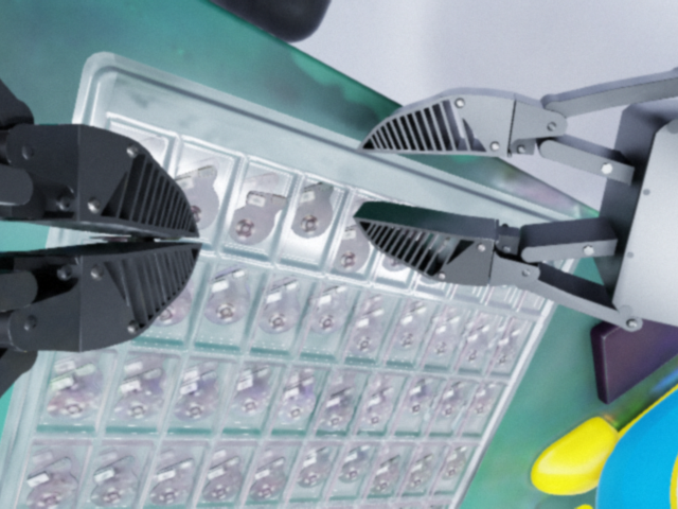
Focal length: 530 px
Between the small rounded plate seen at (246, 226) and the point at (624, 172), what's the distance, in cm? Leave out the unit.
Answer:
15.5
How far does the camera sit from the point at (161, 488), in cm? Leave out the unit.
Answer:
27.1
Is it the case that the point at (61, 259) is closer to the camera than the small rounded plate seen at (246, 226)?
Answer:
Yep
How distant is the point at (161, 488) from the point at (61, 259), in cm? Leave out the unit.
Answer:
19.1
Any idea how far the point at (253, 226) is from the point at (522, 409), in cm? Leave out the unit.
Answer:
25.5
